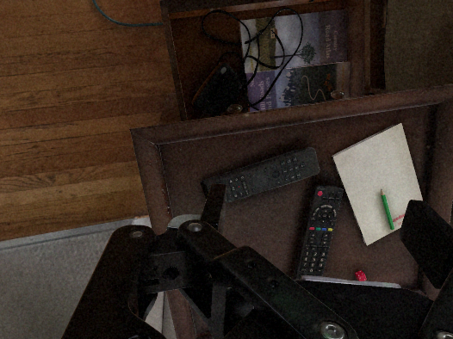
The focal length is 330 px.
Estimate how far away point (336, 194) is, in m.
0.535
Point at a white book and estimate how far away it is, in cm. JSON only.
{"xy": [378, 163], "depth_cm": 54.9}
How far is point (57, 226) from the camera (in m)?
1.172
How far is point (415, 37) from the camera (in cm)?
96.8
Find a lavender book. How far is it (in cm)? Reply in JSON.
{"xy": [324, 42], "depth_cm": 67.7}
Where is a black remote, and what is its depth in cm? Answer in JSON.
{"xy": [308, 266], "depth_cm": 57.1}
